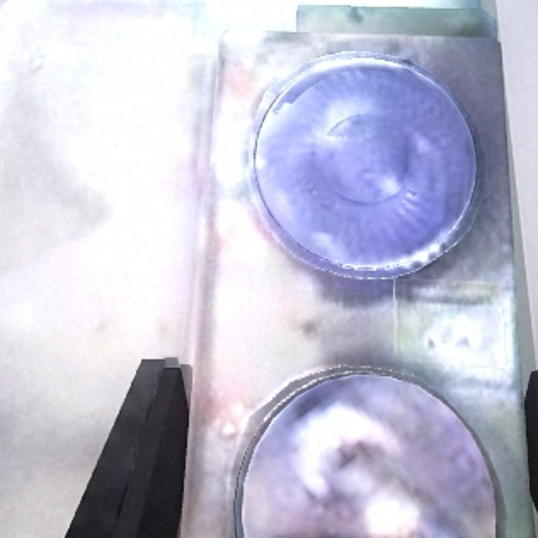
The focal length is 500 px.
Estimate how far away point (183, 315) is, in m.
0.11
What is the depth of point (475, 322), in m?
0.10
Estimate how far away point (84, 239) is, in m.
0.11
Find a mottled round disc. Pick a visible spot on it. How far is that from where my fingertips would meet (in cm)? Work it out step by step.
Where the fingertips would meet: at (355, 406), depth ≈ 9.5 cm
Mottled round disc: at (373, 497), depth ≈ 8.6 cm
Forward = object depth − fingertip depth = 8.6 − 9.5 = -0.9 cm
Right of the fingertips ≈ 0.2 cm
Down from the fingertips ≈ 1.3 cm
Total distance = √(forward² + right² + down²) = √((-0.9)² + 0.2² + 1.3²) = 1.6 cm
